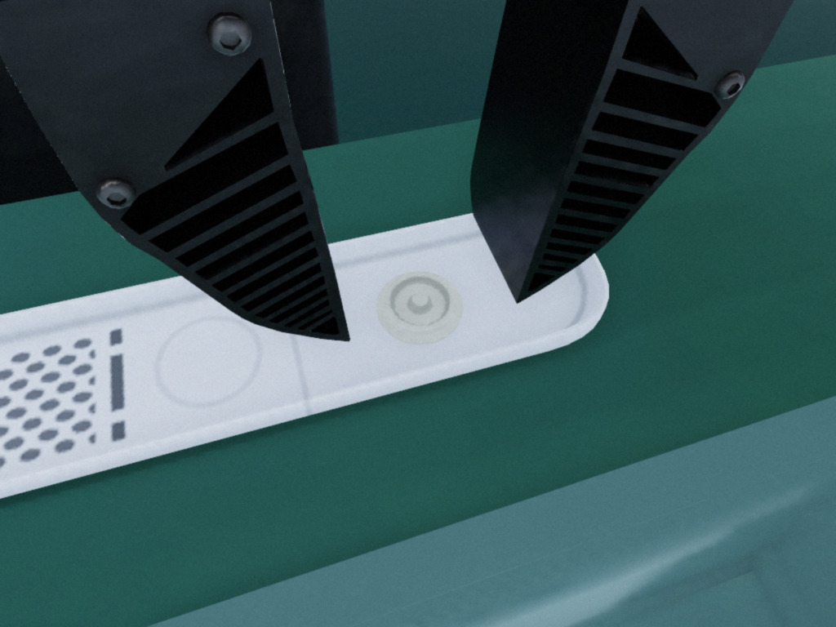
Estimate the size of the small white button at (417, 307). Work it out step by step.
Physical span ≈ 1.8 cm
Edges: (377, 301), (462, 314)
Span in the image = sqrt((462 - 377)^2 + (314 - 301)^2) = 86 px
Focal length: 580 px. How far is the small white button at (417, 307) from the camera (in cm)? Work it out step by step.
Distance from the camera = focal length * physical span / span in the image = 580 * 1.8 / 86 = 12.1 cm
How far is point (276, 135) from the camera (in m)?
0.066
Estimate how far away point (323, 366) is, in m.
0.116
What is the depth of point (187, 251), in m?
0.075
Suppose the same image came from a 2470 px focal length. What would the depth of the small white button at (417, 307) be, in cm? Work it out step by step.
Distance from the camera = focal length * physical span / span in the image = 2470 * 1.8 / 86 = 51.7 cm
